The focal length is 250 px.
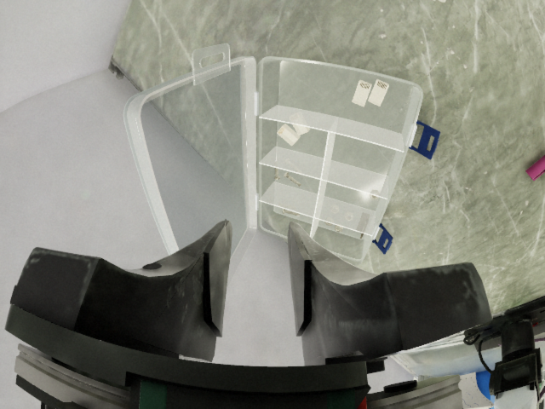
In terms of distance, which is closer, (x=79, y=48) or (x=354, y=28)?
(x=354, y=28)

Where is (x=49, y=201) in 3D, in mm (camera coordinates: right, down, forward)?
(-253, -3, 203)

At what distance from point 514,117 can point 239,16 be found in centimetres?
27.6

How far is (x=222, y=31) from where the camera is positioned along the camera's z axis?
0.685 ft

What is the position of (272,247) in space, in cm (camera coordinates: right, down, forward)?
(0.1, 6.8, 38.7)

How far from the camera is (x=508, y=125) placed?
0.473 ft

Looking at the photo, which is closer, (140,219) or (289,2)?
(289,2)

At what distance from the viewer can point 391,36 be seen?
0.510 feet

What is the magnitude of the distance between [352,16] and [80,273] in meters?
0.232

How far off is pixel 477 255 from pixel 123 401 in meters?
0.349

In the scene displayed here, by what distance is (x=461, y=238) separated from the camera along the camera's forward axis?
23.2 centimetres

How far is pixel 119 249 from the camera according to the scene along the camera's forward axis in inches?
9.49

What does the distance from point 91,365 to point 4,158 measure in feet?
1.138

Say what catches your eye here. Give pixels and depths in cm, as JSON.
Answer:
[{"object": "network plug", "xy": [378, 91], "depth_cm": 18.1}, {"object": "purple marker cap", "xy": [531, 171], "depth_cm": 14.3}]

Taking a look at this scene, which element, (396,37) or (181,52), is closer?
(396,37)

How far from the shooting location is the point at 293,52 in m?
0.200

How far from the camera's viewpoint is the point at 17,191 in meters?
0.177

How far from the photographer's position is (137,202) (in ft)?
0.909
